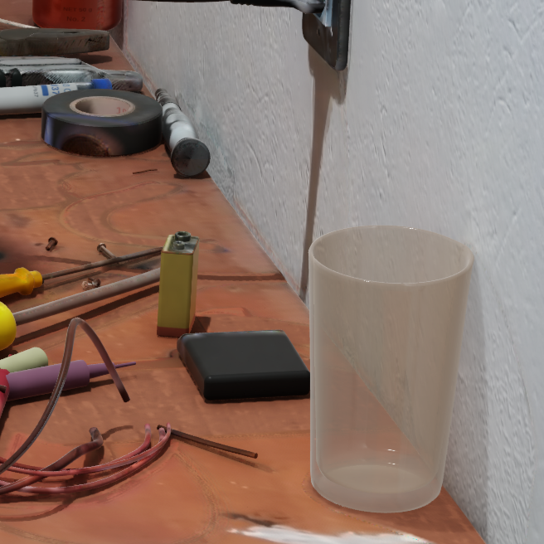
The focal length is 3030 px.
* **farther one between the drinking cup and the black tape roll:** the black tape roll
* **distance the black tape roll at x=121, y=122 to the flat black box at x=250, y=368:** 0.4 meters
